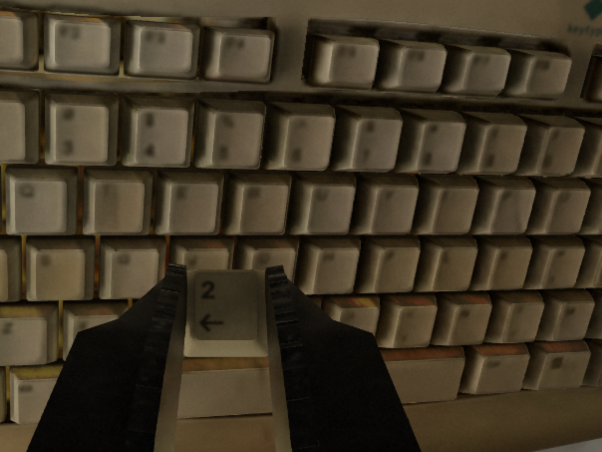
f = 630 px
- How far off is the spot at pixel column 395, row 126 from whoever took this picture?
- around 0.167 m
- What depth does the camera see the spot at pixel column 344, row 361 at?
- around 0.088 m
- How far from the camera would you say the spot at pixel column 492, row 422 is?
- around 0.235 m
- What's the z-distance of the spot at pixel column 533, row 2 from the camera?
- around 0.174 m
- Estimate the camera's range to the spot at pixel column 297, row 290.
- around 0.115 m
- Could you work out the distance between the spot at pixel column 159, row 320 and the spot at pixel column 344, row 361?
- around 0.027 m
- Which is further off, the spot at pixel column 444, row 294 or the spot at pixel column 159, row 320?
- the spot at pixel column 444, row 294
